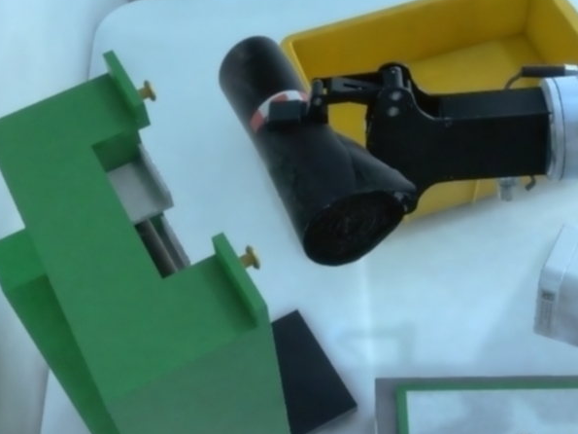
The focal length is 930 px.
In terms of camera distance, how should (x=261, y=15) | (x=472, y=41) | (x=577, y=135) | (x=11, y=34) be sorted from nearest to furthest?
1. (x=577, y=135)
2. (x=11, y=34)
3. (x=472, y=41)
4. (x=261, y=15)

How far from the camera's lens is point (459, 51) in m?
0.86

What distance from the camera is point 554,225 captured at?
2.468ft

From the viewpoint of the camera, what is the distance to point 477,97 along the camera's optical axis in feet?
1.67

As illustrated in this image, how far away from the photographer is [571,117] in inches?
19.18

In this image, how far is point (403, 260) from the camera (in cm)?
74.3

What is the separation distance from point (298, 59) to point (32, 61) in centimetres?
22.7

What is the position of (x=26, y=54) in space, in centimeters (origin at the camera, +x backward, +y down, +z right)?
(-71.1, -12.4, -20.1)

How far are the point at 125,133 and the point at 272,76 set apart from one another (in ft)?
0.35

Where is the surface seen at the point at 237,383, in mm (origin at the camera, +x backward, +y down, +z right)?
(-441, 78, -24)

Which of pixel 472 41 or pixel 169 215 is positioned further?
pixel 472 41

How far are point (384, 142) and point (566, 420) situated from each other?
0.23 meters

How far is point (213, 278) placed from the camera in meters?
0.43

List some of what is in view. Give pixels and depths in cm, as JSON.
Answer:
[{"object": "green rack", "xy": [153, 380], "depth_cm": 39.9}, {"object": "black garbage bag roll", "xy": [347, 181], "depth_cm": 47.0}]

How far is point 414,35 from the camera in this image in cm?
82.9

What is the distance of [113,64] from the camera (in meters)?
0.49

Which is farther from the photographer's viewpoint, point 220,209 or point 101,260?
point 220,209

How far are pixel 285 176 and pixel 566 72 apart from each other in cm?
18.4
